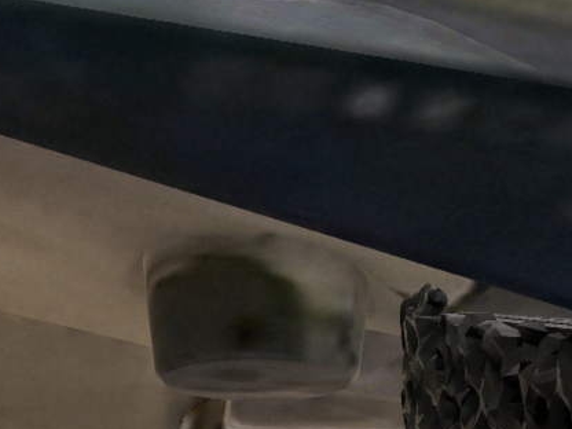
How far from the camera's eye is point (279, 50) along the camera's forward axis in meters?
0.171

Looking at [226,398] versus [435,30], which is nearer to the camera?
[435,30]

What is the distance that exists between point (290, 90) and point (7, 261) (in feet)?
0.399

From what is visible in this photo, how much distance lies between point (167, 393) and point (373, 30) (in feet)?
0.652

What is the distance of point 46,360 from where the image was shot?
0.337 metres

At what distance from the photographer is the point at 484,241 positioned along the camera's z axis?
0.216 m

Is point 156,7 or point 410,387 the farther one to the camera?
point 156,7

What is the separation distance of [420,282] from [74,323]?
0.427 feet

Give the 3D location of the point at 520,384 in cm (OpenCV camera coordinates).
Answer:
(1.5, 1.1, 6.7)

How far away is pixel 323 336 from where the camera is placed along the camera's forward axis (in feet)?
0.773

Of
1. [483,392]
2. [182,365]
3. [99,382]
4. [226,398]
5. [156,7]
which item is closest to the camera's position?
[483,392]

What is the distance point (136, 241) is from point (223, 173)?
61mm

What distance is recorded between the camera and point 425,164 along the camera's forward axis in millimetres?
196

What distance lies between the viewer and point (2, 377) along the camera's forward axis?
331 millimetres

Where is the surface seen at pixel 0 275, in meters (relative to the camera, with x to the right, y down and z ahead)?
(-0.079, 0.017, 0.290)

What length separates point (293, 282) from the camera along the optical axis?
0.769ft

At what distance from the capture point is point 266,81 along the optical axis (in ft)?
0.578
